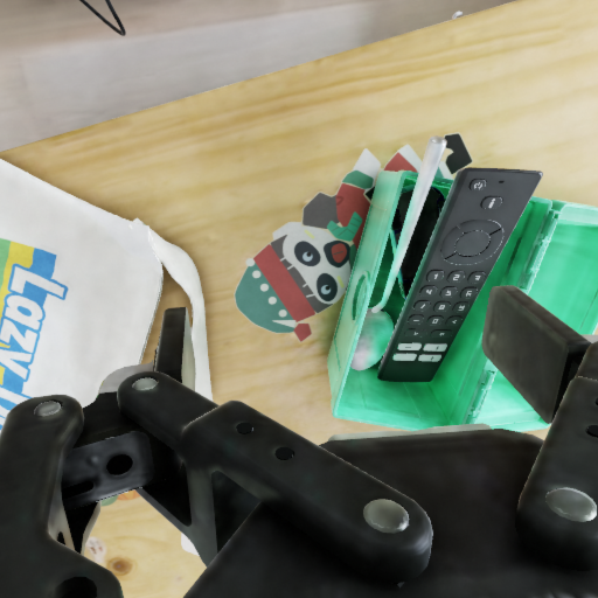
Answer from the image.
Input: i need the depth for the black remote at [438, 283]
Use cm. Tell me briefly.
Output: 29.9 cm from the camera.
Input: Which is more close to camera, the teaspoon at [371, 331] or the spot at pixel [422, 493]? Tell me briefly.
Output: Should be the spot at pixel [422, 493].
Input: From the camera, how far is the spot at pixel [486, 80]? Use cm. Tell me briefly.
Output: Roughly 31.8 cm from the viewpoint.
